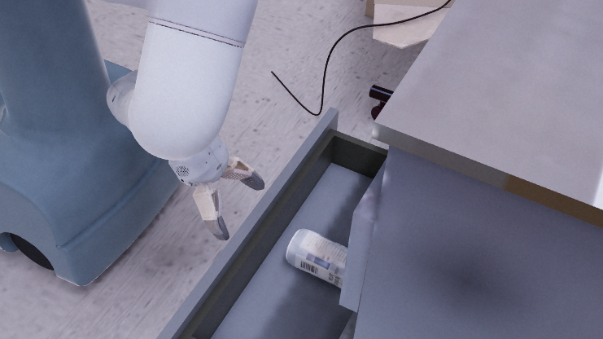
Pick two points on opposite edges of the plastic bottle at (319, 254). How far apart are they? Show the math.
Real size ≈ 6.8 cm
Edge pixels: (311, 273), (327, 238)
Size in pixels = √((327 - 311)² + (273 - 238)²) = 38 px
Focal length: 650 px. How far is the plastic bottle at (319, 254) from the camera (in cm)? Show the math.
Distance from the camera = focal length × real size / size in pixels = 650 × 6.8 / 38 = 116.3 cm
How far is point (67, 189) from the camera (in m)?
1.12
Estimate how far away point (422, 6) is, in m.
1.51
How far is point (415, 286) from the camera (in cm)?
53.6
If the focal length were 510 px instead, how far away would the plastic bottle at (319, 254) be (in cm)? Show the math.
Distance from the camera = focal length × real size / size in pixels = 510 × 6.8 / 38 = 91.3 cm
